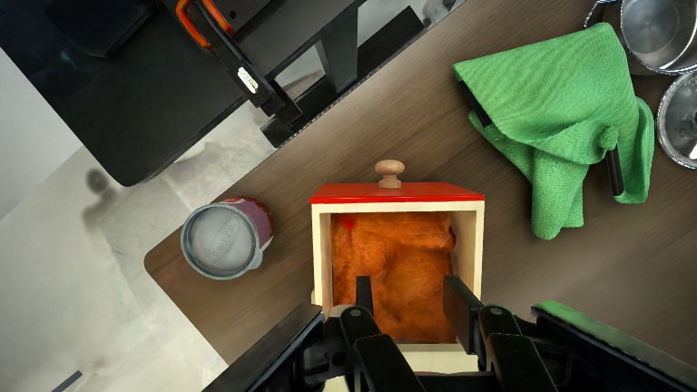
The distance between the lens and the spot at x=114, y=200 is 105 cm.
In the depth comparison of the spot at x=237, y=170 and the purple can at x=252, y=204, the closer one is the purple can at x=252, y=204.
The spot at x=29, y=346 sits 113 cm from the camera.
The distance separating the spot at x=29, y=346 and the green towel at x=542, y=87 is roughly 175 cm.
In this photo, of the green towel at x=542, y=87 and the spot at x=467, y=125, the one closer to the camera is the green towel at x=542, y=87.
